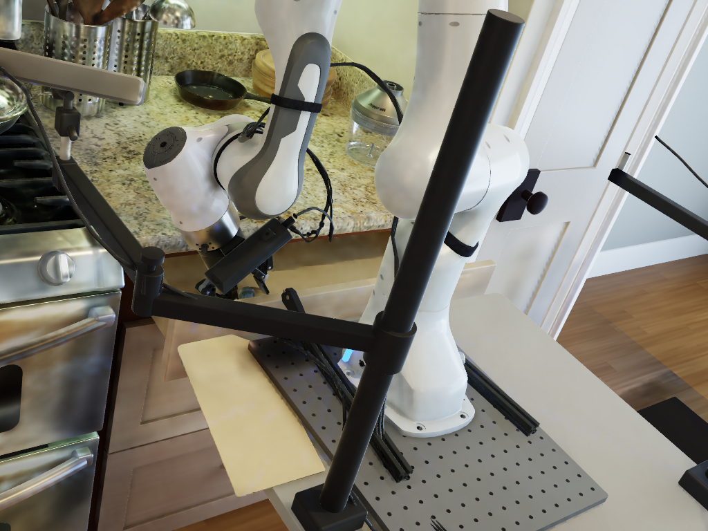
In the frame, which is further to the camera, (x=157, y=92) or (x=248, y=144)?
(x=157, y=92)

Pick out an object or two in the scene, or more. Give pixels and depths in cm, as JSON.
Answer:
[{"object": "pale yellow rectangular panel", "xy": [244, 405], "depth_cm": 107.9}, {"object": "small black frying pan", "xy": [189, 90], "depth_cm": 176.8}]

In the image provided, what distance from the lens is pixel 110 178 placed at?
4.486 feet

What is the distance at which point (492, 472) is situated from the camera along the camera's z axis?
1076 mm

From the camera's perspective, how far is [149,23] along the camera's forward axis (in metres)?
1.551

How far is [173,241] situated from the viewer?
1.269 metres

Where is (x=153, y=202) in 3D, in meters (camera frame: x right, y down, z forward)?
(-0.334, -0.104, 1.337)

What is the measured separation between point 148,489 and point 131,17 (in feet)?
3.090

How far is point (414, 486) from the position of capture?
1017mm

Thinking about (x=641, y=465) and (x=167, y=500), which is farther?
(x=167, y=500)

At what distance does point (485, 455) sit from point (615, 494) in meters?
0.198

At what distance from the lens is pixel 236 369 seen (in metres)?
1.135

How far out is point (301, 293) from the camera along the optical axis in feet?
4.277

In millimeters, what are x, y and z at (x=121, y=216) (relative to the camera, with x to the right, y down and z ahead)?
(-371, -78, 1276)

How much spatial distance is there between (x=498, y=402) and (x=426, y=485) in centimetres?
22.5

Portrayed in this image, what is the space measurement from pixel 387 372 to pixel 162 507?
106.1cm

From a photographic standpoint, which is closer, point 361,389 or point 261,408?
point 361,389

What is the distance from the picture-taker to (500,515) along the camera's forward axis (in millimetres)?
1014
